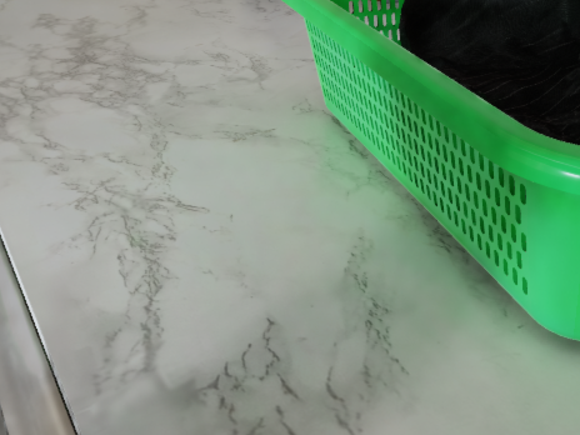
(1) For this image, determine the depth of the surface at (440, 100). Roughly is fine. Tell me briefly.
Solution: Roughly 26 centimeters from the viewpoint.
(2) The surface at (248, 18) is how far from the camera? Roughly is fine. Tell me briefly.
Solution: Around 74 centimeters.
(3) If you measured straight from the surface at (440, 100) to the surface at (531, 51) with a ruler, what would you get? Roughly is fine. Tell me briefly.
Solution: roughly 20 centimeters
